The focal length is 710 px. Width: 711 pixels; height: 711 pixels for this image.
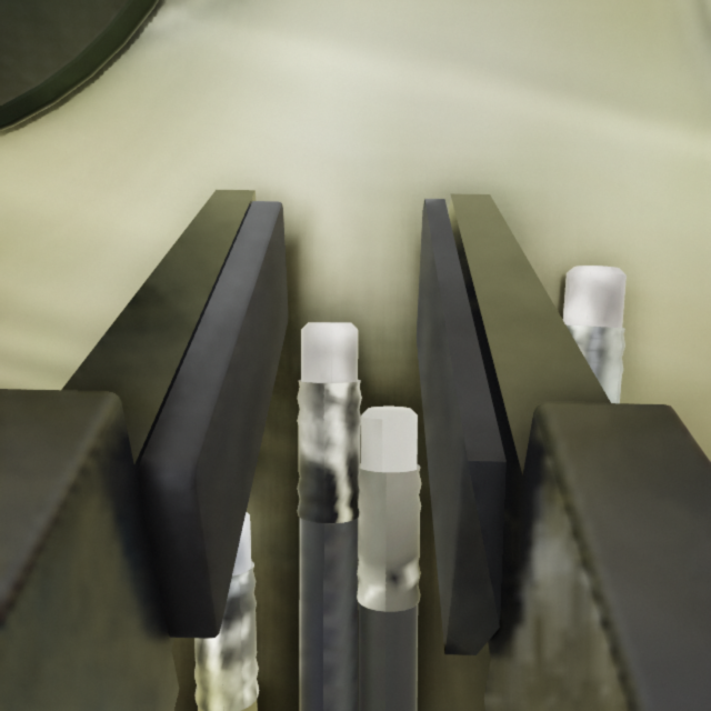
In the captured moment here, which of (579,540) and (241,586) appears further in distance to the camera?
(241,586)

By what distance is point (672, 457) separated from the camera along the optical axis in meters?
0.031

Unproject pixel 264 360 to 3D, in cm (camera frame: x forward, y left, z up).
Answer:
(6.3, 0.8, 0.0)

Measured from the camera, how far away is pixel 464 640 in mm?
44

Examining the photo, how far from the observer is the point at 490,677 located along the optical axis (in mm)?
45

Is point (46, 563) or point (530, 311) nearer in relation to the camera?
point (46, 563)

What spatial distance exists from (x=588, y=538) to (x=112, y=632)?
23mm

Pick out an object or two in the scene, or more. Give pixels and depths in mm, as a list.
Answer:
- dark grey pencil [334, 516]: 82 mm

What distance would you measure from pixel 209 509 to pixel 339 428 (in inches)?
1.59

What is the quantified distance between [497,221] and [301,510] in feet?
0.131

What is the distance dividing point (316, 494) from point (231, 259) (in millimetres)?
33

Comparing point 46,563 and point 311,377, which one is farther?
point 311,377

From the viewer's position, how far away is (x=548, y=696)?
0.031 m

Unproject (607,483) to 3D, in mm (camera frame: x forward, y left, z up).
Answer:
(29, -10, -5)

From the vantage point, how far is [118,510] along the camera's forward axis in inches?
1.38

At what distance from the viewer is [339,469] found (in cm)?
8.2

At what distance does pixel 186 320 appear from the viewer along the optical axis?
50 mm

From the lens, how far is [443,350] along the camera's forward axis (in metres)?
0.050
